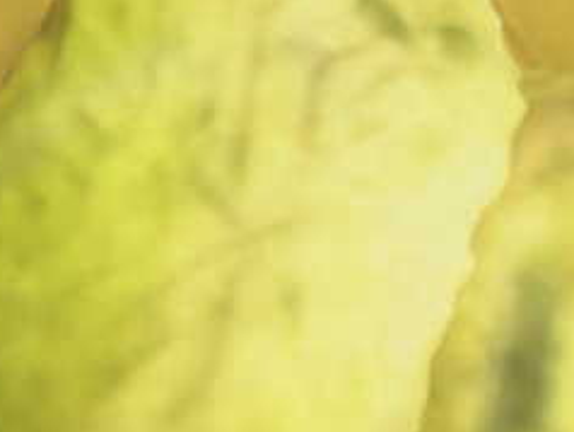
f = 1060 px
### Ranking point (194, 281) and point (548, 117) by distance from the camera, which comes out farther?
point (548, 117)

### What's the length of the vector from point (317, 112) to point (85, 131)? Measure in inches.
1.5

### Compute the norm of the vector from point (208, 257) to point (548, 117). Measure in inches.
2.9

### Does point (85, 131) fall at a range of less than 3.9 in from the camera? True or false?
False

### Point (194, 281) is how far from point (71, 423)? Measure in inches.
1.1

